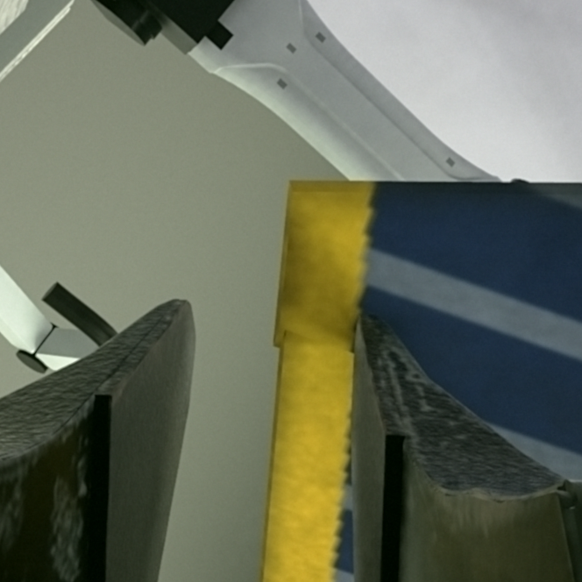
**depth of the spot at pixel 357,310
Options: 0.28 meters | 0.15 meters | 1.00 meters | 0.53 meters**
0.15 meters

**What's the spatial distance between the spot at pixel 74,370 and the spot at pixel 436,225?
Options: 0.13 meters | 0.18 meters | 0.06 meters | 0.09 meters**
0.06 meters

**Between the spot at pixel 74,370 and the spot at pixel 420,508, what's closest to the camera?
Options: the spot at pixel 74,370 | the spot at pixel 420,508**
the spot at pixel 420,508

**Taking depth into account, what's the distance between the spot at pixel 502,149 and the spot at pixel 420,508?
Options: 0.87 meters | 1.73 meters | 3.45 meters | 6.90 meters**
0.87 meters

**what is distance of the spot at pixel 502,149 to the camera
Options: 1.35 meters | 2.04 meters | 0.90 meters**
0.90 meters

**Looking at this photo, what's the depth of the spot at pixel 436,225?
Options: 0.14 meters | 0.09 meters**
0.14 meters

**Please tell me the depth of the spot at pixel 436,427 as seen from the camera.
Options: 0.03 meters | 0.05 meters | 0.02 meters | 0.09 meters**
0.09 meters

